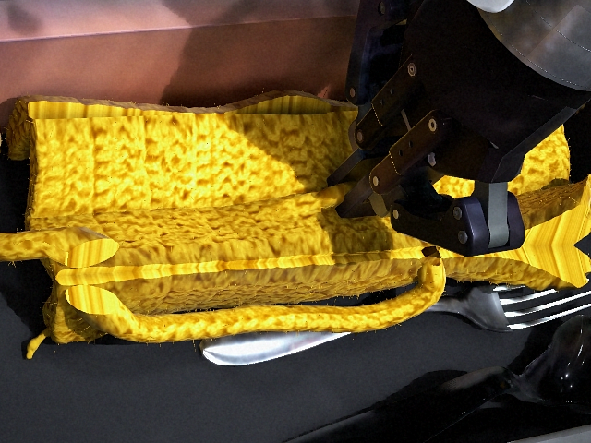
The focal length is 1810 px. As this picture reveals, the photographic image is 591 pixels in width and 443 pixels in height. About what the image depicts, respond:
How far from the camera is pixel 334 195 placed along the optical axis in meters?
0.791

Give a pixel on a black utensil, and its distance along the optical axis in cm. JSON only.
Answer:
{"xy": [556, 381], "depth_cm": 85.9}

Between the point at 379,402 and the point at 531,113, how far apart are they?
19.7 centimetres

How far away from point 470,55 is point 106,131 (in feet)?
0.579

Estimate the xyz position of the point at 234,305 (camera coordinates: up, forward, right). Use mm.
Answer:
(-37, 801, -27)

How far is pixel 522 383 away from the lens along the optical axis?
0.827 metres

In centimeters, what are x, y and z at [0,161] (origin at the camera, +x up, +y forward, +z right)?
(2.6, 79.1, -12.9)

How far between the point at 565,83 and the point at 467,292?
0.236 meters

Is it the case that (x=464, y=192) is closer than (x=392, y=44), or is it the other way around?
(x=392, y=44)

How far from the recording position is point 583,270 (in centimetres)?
83.9

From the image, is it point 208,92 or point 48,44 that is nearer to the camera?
point 48,44

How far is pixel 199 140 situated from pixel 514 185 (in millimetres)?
169

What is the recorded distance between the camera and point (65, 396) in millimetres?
755

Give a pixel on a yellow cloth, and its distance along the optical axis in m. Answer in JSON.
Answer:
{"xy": [93, 206], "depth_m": 0.766}

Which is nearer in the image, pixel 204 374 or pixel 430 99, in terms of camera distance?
pixel 430 99

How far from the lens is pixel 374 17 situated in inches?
29.41

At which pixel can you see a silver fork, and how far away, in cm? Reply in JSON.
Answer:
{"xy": [488, 302], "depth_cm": 86.4}

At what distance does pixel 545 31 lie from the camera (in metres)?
0.618

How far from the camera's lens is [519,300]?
0.872 metres

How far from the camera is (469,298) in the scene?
2.807 feet
